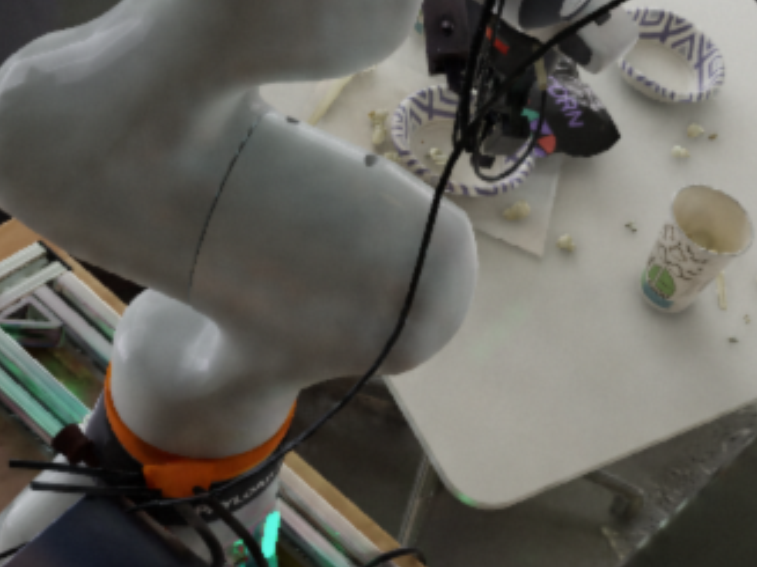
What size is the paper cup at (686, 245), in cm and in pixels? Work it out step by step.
Real span: about 13.0 cm
Edges: (641, 291), (733, 199)
Span in pixels = sqrt((733 - 641)^2 + (291 - 199)^2) = 130 px
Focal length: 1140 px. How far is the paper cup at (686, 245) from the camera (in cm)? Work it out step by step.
Distance from the camera = focal length * real span / span in pixels = 1140 * 13.0 / 130 = 114.0 cm
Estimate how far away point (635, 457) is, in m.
2.01
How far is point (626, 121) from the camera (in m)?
1.31
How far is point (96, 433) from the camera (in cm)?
71.7
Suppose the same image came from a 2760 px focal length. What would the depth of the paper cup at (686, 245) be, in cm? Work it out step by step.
Distance from the camera = focal length * real span / span in pixels = 2760 * 13.0 / 130 = 276.0 cm
